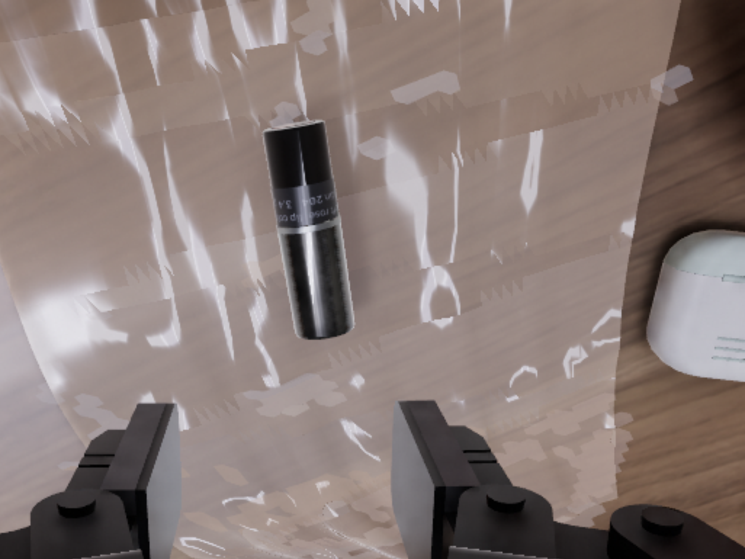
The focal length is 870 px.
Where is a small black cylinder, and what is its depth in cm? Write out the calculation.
Pixel: (310, 212)
Edge pixels: (292, 123), (327, 338)
Span in the image = √((327 - 292)² + (338 - 123)²) = 218 px
Real span ≈ 6.2 cm
Depth = focal length · real span / span in the image = 870 · 6.2 / 218 = 24.7 cm
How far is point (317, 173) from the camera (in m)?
0.242
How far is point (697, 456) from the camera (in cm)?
29.2
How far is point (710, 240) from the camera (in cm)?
25.4
